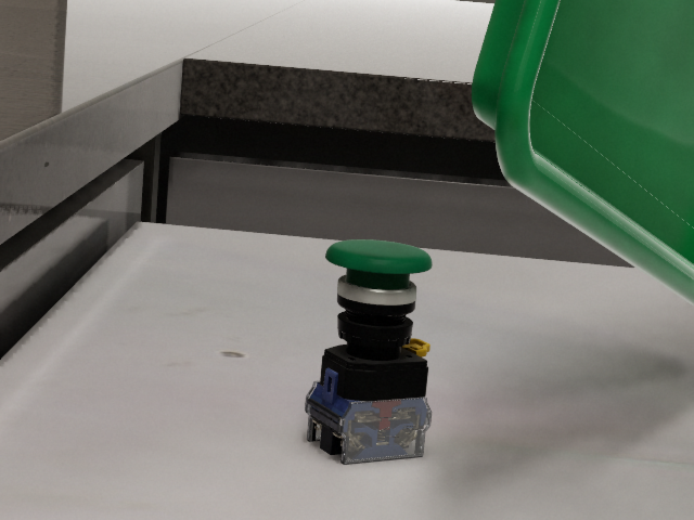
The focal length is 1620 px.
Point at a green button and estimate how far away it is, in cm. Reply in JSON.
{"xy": [388, 375], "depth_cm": 56.5}
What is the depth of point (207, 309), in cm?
77.3
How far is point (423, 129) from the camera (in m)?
1.029
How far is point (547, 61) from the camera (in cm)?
51.8
